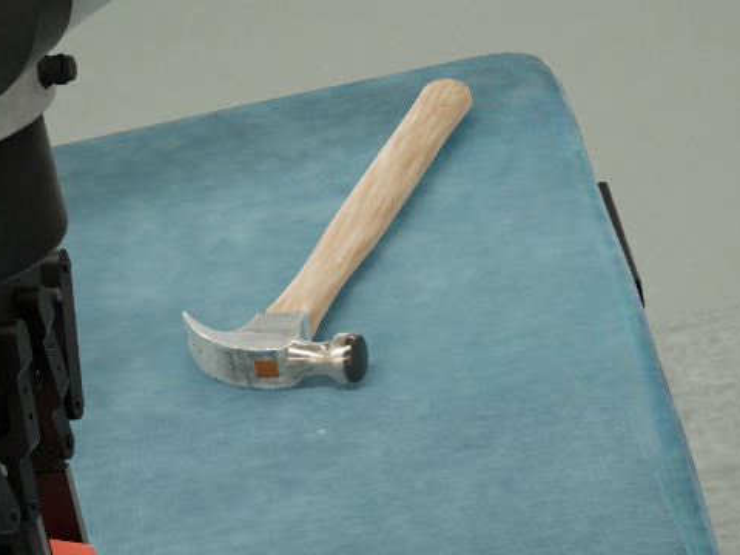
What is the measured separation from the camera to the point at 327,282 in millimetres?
1658

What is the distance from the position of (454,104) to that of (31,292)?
2.131 feet

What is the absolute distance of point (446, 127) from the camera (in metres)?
1.808

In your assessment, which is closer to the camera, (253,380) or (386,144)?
(253,380)

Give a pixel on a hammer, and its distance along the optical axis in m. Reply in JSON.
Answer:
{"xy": [245, 361], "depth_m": 1.603}

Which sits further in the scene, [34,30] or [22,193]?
[22,193]

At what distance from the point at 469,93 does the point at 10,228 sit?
713 millimetres

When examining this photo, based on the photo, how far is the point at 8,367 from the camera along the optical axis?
1178mm

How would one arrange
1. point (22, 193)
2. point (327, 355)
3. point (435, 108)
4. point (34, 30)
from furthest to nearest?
1. point (435, 108)
2. point (327, 355)
3. point (22, 193)
4. point (34, 30)

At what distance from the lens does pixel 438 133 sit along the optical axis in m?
1.799

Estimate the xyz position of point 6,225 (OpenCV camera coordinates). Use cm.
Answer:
(-11.6, -1.6, 115.1)

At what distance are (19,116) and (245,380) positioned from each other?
48.1 centimetres

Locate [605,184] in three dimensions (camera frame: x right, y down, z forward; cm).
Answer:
(11.8, -4.7, 181.8)

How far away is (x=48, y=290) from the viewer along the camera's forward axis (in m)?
1.241

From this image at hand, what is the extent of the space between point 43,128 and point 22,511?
12.8 centimetres

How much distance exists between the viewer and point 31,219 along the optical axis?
1.158 meters

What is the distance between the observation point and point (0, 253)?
1.152 m

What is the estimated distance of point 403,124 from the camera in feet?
5.917
